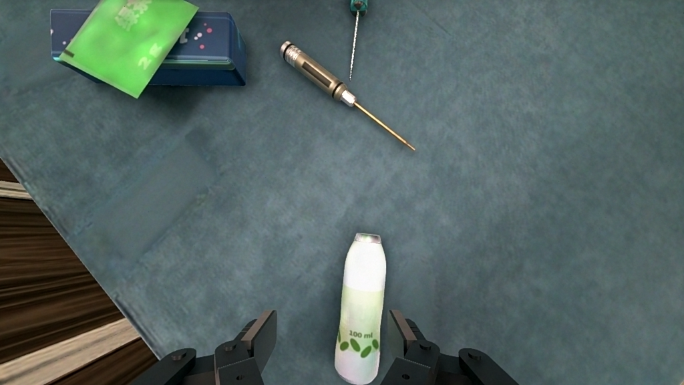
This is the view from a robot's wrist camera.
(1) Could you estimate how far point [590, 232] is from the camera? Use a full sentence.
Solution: The range from the camera to point [590, 232] is 23.2 cm.
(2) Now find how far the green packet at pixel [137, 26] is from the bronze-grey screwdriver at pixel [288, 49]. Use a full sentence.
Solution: Between the bronze-grey screwdriver at pixel [288, 49] and the green packet at pixel [137, 26], the distance is 12.8 cm.
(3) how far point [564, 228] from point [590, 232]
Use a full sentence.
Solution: In the real scene, point [564, 228] and point [590, 232] are separated by 2.7 cm, point to point.
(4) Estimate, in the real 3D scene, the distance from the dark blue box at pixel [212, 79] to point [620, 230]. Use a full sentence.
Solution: The estimated distance from point [620, 230] to the dark blue box at pixel [212, 79] is 44.2 cm.
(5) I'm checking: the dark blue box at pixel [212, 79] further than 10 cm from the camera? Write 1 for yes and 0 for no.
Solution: 1
